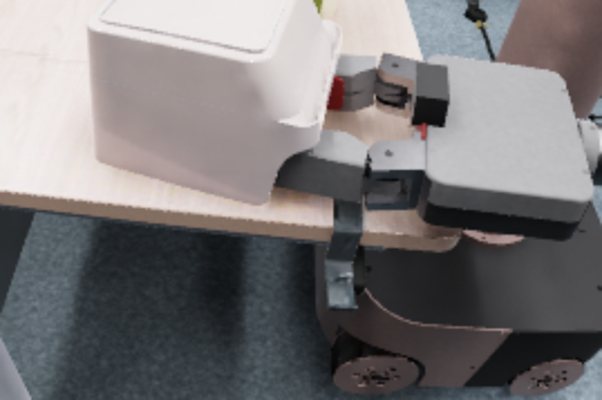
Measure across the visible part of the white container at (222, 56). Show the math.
Real size ~ 16.0 cm
Opposite edges: (87, 43), (326, 101)
Apparent size = sqrt((326 - 87)**2 + (101 - 43)**2) = 246 px
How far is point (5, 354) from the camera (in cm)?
65.6
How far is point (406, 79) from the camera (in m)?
0.43
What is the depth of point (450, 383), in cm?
91.6
